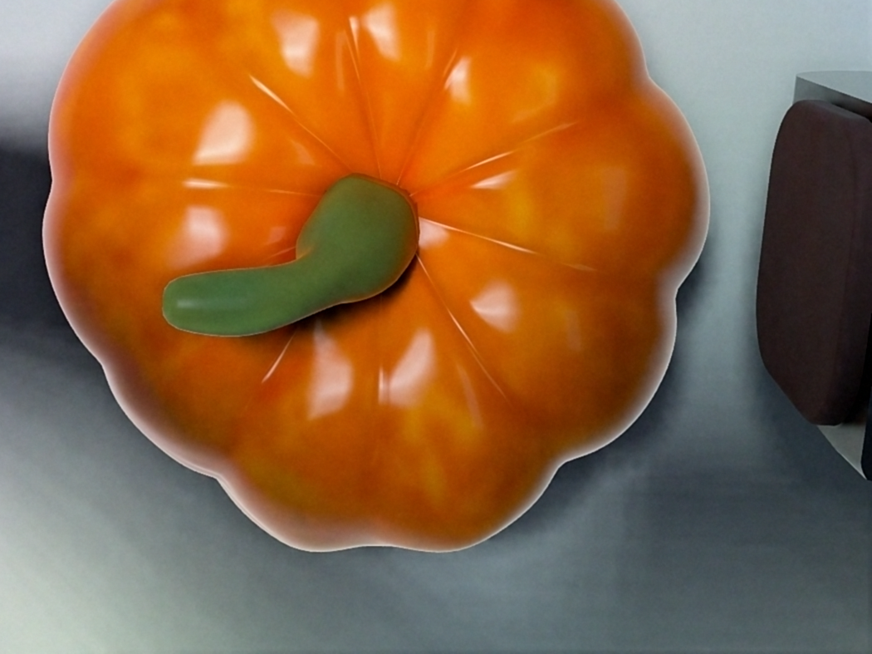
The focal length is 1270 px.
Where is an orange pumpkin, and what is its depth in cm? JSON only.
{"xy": [385, 222], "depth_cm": 13.3}
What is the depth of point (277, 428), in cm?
14.3
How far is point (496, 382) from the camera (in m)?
0.141
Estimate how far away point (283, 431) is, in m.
0.142
